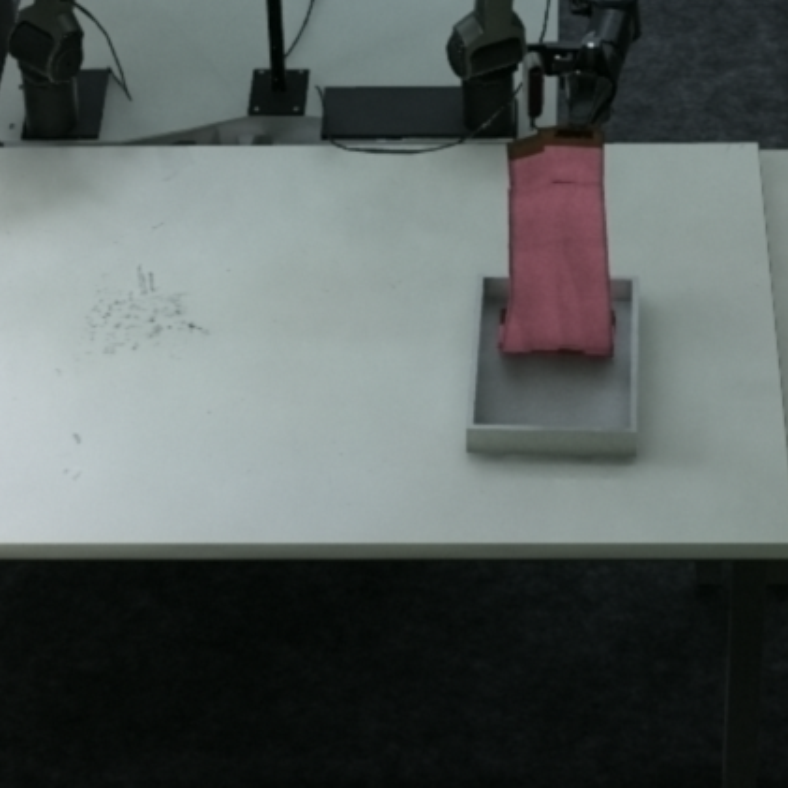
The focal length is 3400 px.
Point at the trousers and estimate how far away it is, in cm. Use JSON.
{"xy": [554, 317], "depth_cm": 413.7}
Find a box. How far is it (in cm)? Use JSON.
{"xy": [566, 388], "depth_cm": 419.1}
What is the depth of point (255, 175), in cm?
457.6
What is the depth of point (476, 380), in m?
4.166
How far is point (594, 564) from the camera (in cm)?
503.6
